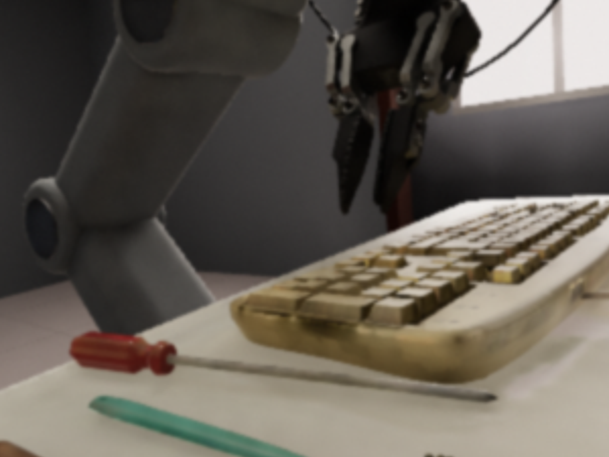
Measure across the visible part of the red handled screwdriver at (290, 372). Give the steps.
Real size ≈ 19.6 cm
Opposite edges: (71, 348), (492, 395)
Size in the image = √((492 - 71)² + (395 - 348)²) = 424 px
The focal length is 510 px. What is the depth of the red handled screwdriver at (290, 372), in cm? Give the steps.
Depth = focal length × real size / size in the image = 510 × 19.6 / 424 = 23.6 cm
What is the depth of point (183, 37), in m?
0.543
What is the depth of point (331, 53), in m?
0.327
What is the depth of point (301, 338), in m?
0.247
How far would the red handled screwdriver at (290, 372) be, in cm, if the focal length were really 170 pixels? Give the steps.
Depth = focal length × real size / size in the image = 170 × 19.6 / 424 = 7.9 cm
